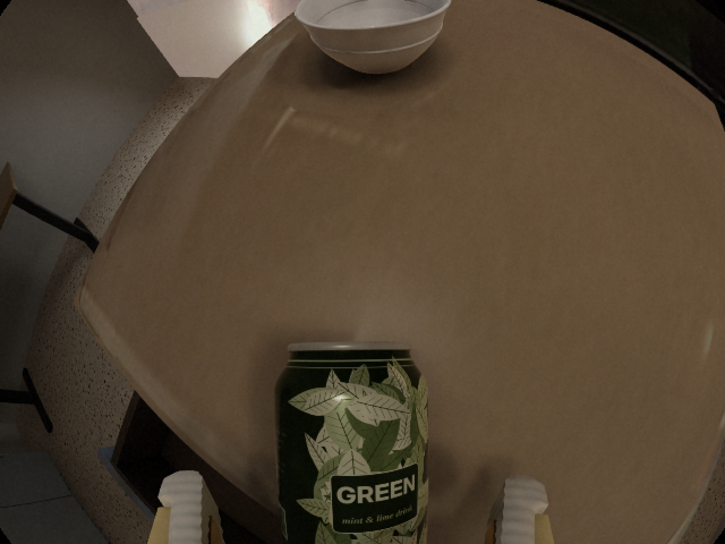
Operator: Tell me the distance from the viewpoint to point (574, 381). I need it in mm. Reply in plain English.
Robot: The camera sees point (574, 381) at a depth of 138 millimetres.
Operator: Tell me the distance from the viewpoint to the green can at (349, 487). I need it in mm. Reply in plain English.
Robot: The camera sees the green can at (349, 487) at a depth of 85 millimetres.
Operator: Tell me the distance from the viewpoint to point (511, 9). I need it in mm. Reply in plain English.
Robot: The camera sees point (511, 9) at a depth of 244 millimetres.
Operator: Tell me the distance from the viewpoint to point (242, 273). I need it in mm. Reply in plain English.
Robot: The camera sees point (242, 273) at a depth of 186 millimetres.
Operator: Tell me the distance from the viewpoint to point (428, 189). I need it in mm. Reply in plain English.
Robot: The camera sees point (428, 189) at a depth of 185 millimetres.
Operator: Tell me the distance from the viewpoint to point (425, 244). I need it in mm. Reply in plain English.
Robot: The camera sees point (425, 244) at a depth of 175 millimetres.
